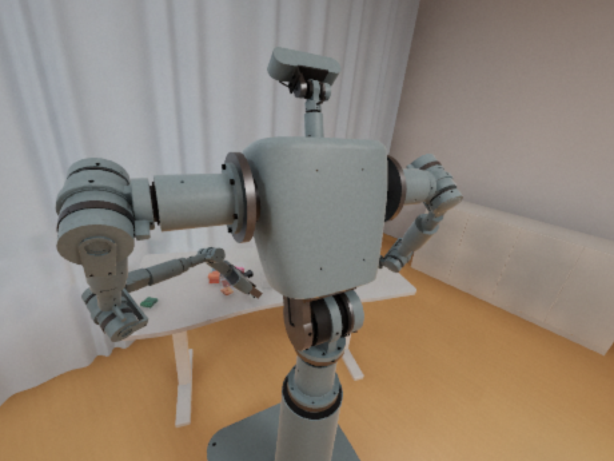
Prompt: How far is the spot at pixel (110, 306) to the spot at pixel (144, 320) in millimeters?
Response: 84 mm

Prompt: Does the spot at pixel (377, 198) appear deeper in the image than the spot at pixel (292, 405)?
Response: no

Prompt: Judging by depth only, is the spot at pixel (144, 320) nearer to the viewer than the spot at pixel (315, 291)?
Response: no

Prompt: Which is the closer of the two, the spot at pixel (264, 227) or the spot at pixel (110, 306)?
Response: the spot at pixel (264, 227)

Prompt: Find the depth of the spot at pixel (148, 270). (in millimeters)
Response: 801 mm

